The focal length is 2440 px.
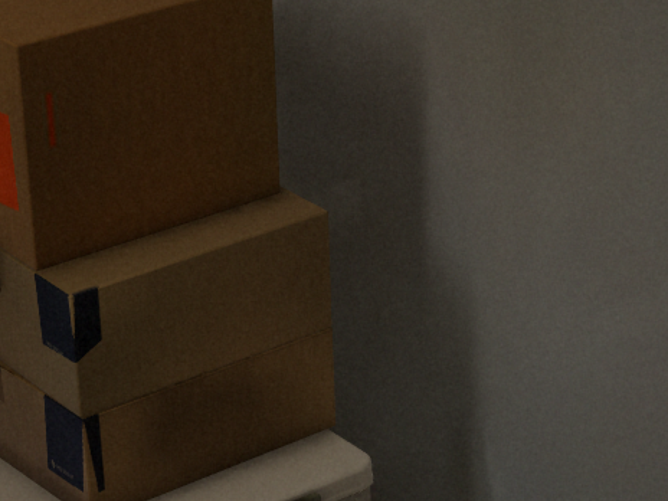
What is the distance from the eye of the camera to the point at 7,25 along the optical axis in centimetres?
189.0

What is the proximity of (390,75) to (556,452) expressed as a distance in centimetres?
36.1

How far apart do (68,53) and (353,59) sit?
1.250 ft

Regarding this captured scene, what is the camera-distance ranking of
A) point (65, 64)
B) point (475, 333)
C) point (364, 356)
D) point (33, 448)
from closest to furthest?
point (65, 64)
point (33, 448)
point (475, 333)
point (364, 356)

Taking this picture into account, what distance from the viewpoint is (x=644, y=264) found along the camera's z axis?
1.970 metres

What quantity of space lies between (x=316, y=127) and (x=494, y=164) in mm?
241

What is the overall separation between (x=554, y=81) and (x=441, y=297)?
28.0 cm

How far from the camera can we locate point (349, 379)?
2335 millimetres

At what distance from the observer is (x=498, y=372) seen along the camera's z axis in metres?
2.155

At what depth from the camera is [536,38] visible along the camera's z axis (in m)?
1.992

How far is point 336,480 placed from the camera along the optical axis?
2028 mm

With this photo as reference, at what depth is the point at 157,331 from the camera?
6.403 feet

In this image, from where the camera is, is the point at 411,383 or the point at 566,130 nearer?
the point at 566,130

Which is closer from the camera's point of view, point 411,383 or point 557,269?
point 557,269

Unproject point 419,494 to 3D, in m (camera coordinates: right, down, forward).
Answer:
(0.081, 0.230, 2.300)

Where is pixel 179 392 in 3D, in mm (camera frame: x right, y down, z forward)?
(-126, 115, 1985)

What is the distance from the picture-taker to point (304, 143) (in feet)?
7.485
